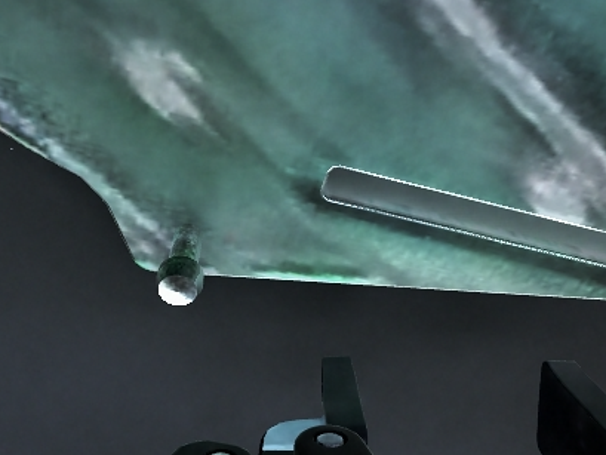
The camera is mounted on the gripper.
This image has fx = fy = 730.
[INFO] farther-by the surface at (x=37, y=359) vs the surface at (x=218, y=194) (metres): 0.059
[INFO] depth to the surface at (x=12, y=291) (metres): 0.223
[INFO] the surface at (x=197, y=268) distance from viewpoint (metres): 0.171
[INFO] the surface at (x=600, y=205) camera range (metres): 0.184
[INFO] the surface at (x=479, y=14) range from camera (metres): 0.156
